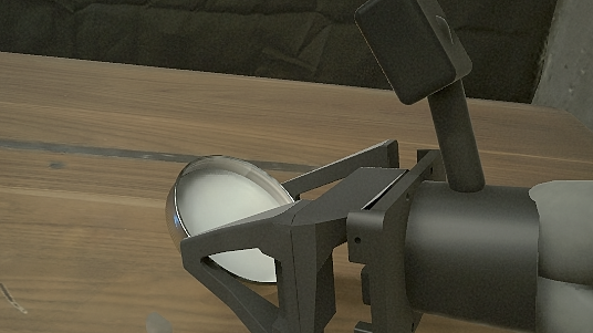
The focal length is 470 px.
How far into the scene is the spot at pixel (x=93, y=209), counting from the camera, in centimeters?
40.1 centimeters or so.

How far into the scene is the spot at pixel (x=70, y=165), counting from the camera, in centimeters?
45.5 centimeters or so.

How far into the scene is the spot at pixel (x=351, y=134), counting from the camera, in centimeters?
57.8 centimeters or so.

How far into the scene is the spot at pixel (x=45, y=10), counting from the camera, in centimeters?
75.6 centimeters or so.

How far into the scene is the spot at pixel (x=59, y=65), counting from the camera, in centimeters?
67.1 centimeters or so.

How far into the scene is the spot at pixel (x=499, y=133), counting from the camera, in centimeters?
62.6 centimeters or so.

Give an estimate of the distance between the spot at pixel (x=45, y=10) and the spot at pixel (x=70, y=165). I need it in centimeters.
Approximately 44.1 centimeters.

